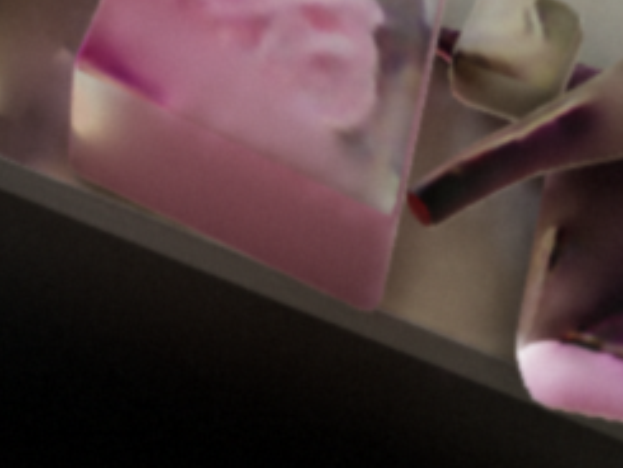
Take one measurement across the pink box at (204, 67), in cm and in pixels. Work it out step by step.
Real size ~ 7.2 cm
Edge pixels: (89, 27), (413, 140)
Size in pixels = sqrt((413 - 89)**2 + (140 - 27)**2) = 343 px
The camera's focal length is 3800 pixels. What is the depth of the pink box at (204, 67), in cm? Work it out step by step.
Distance = focal length * real size / size in pixels = 3800 * 7.2 / 343 = 79.8 cm
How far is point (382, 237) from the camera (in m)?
0.779
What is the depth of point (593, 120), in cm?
78.1
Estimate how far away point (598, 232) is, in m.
0.793
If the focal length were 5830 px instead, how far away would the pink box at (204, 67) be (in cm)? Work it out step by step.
Distance = focal length * real size / size in pixels = 5830 * 7.2 / 343 = 122.4 cm
